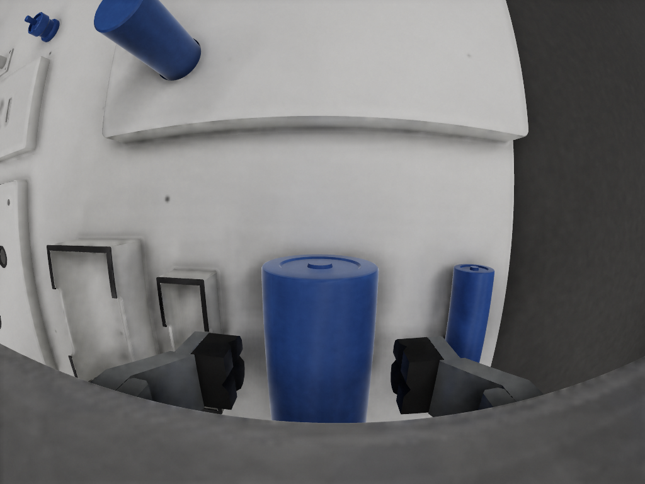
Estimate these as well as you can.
how far to the spot at (546, 176) from the fingertips
(Unit: m)
0.12
Estimate how far the spot at (451, 334) sits to the left or right of the gripper tips. (Unit: m) Positive means left.
-0.05
how much sideways and how much vertical for the gripper to target the spot at (242, 192)
(Unit: m) Count left and up as positive.
0.03, 0.05
